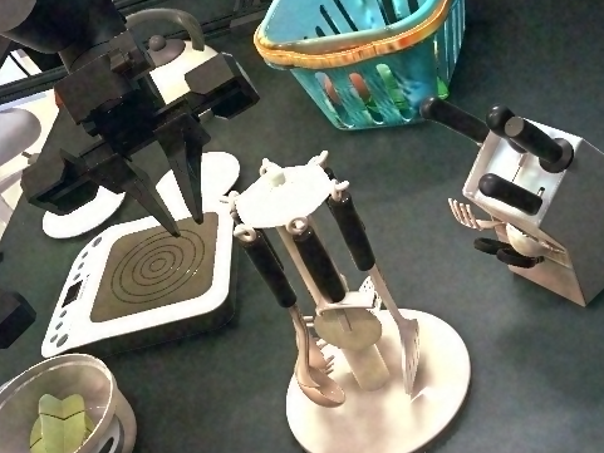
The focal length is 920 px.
Is the toy fork seen at <461, 217> less than 90 centimeters out from the lens?
=> Yes
How far from the camera would you say pixel <362, 20> is?
=> Pixel <362, 20> sits about 103.3 centimeters away.
Not the pixel distance, the real one: how far is the toy spoon seen at <531, 249> from pixel <180, 260>?
=> About 34.3 centimeters apart.
which one is more distant pixel <254, 339> or the toy spoon seen at <531, 249>
=> pixel <254, 339>
If you measured straight from the toy slotted turner seen at <408, 358> to the toy fork seen at <461, 217> with a ruler, what would you get?
=> About 10.5 centimeters, straight-line.
In this picture, how far from the camera is the black handled knife seen at <486, 142>?
=> Approximately 62.4 centimeters.
Distance of pixel <403, 93> from the lens?
=> I'd estimate 86.2 centimeters.
farther from camera: the sharpening steel seen at <549, 154> or pixel <178, 360>?
=> Pixel <178, 360> sits farther back.
